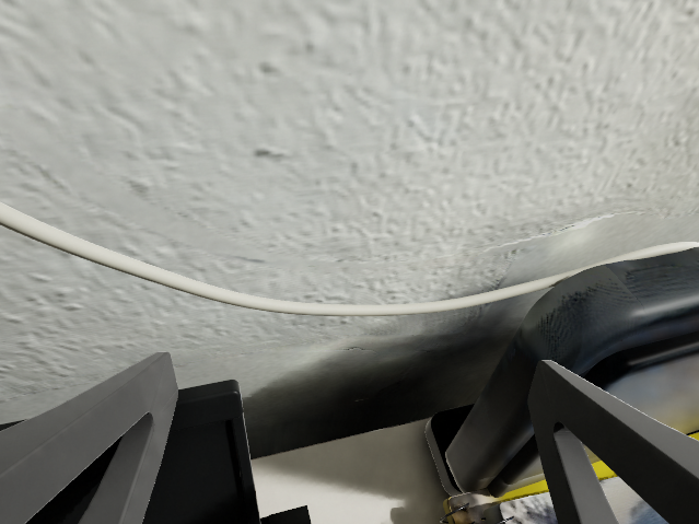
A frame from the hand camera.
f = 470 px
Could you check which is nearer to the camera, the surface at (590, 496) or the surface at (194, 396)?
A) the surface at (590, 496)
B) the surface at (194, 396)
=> A)
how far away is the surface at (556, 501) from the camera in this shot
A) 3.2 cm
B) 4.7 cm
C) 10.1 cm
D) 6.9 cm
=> C)
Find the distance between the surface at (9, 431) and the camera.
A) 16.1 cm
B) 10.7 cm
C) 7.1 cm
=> C)
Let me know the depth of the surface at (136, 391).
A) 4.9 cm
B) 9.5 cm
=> B)
